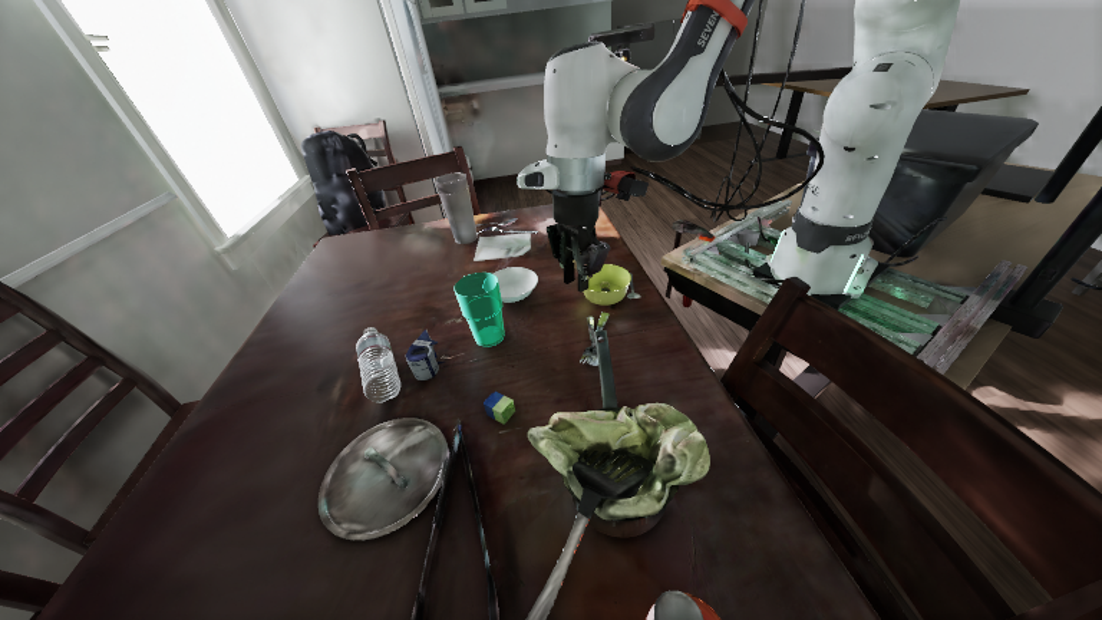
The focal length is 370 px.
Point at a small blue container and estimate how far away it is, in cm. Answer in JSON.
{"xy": [418, 359], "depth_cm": 69.3}
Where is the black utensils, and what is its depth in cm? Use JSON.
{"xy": [441, 510], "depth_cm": 51.3}
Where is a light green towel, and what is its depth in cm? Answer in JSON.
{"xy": [571, 429], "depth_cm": 49.3}
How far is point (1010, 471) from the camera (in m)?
0.341
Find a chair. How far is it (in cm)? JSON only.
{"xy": [993, 464], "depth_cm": 35.3}
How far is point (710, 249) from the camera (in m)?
0.910
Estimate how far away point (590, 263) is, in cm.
59.3
